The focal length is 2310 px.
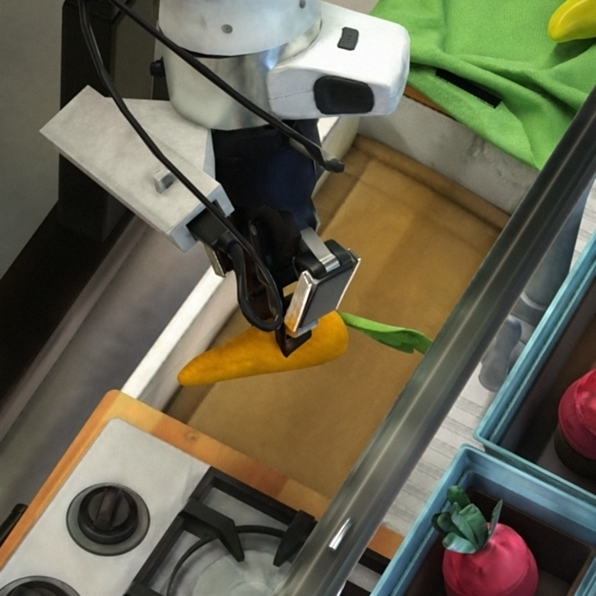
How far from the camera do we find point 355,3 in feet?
7.991

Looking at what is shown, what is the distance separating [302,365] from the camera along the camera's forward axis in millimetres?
1361

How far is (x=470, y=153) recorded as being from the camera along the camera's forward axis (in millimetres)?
1638

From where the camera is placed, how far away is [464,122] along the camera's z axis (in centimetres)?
159.8

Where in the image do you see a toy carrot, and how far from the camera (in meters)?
(329, 333), 1.360 meters

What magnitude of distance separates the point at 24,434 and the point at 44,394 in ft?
0.152

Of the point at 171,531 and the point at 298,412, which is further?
the point at 298,412

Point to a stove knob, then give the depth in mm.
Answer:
[114, 524], 1365 mm

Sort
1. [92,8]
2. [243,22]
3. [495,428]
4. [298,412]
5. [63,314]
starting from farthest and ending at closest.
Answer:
[63,314] → [92,8] → [298,412] → [495,428] → [243,22]

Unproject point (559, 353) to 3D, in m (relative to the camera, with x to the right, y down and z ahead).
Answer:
(0.151, 0.032, 1.336)

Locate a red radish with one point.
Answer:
(497, 571)

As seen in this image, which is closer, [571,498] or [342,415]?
[571,498]

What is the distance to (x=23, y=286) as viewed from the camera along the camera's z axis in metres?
2.119

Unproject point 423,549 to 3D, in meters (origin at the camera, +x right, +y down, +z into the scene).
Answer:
(0.067, 0.134, 1.230)

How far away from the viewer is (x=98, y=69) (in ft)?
3.801

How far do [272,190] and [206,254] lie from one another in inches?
38.25

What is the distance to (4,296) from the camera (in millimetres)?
2110

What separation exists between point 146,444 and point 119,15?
59.7cm

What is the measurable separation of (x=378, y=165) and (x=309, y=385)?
19.6 cm

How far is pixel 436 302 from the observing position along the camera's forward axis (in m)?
1.633
